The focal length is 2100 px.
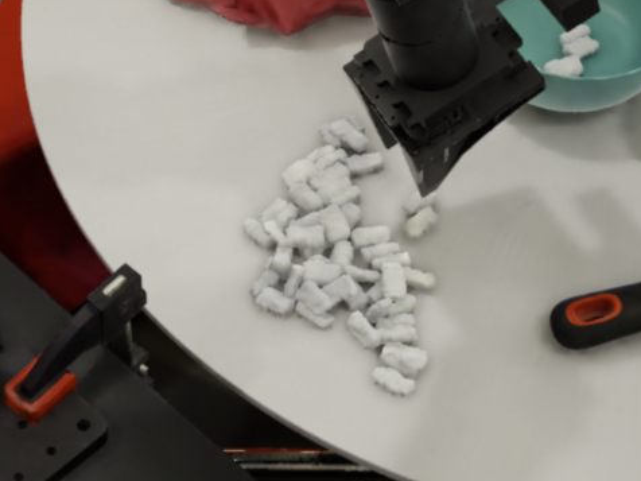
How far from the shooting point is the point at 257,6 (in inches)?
60.60

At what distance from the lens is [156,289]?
1.422 m

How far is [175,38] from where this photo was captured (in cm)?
156.2

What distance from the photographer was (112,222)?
1.455 meters

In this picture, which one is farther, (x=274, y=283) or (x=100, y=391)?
(x=274, y=283)

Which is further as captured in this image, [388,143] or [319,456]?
[319,456]

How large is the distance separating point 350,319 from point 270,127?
18.4cm

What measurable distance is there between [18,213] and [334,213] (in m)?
0.630

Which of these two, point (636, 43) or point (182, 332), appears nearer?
point (182, 332)

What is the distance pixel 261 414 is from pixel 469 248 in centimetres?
82.9

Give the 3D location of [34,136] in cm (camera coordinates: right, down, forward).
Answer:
(-26.3, -9.5, 192.8)

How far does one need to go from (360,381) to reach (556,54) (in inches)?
12.97

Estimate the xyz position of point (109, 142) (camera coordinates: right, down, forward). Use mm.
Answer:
(-151, -70, 1499)

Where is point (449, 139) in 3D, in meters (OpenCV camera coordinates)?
(0.081, -0.064, 1.330)

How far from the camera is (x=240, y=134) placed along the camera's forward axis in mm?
1508

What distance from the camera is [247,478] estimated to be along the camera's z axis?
4.075 feet

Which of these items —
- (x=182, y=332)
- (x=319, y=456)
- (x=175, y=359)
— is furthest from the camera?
(x=175, y=359)

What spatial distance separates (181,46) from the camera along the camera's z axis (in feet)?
5.109

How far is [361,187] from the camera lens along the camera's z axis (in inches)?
58.38

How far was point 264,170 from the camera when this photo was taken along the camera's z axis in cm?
148.9

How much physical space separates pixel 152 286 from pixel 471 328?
218mm

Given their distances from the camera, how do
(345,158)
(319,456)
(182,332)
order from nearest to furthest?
(182,332)
(345,158)
(319,456)

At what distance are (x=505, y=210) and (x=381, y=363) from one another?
0.161 meters
